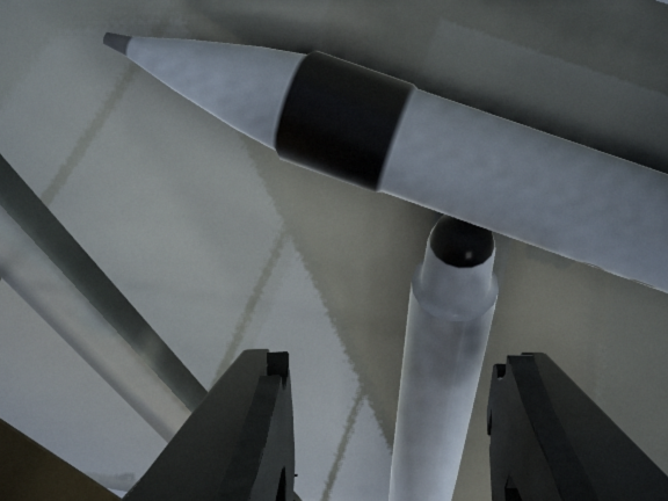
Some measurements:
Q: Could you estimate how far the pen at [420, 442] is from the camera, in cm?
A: Its depth is about 11.9 cm.
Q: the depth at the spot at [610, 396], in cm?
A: Somewhere near 11.4 cm.
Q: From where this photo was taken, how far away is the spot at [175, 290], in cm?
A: Estimated at 12.8 cm.
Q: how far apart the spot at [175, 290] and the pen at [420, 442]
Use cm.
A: Just about 4.0 cm.
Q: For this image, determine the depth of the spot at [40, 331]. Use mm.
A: Approximately 155 mm.
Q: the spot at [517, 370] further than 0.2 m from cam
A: No
